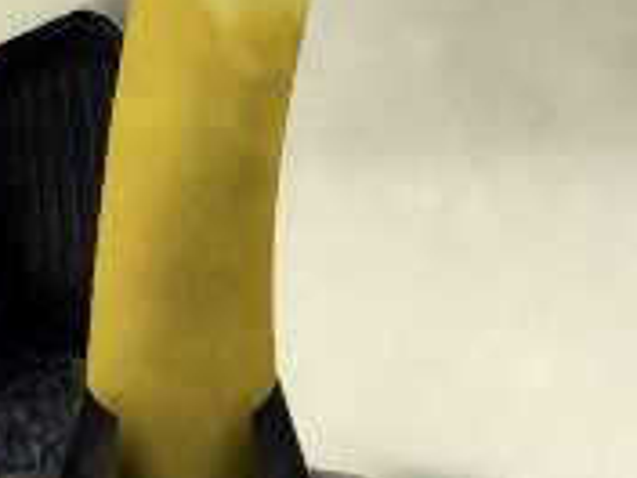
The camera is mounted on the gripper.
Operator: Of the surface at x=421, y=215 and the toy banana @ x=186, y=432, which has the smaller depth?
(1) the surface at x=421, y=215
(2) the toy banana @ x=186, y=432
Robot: 2
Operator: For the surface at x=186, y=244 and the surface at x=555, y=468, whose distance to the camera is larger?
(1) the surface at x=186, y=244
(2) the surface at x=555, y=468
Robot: 2
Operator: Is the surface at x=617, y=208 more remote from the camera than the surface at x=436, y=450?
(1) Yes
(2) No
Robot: 2
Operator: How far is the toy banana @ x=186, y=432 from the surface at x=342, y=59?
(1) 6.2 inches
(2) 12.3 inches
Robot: 1
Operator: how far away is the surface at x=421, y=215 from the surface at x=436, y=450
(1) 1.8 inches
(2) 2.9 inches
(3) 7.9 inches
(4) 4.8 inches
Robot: 2
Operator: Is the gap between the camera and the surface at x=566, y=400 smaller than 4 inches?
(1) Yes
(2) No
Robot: 2
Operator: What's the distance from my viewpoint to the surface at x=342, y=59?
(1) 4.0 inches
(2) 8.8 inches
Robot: 2
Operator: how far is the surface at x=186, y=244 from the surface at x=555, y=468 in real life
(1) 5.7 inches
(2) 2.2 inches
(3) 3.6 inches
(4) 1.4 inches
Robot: 1
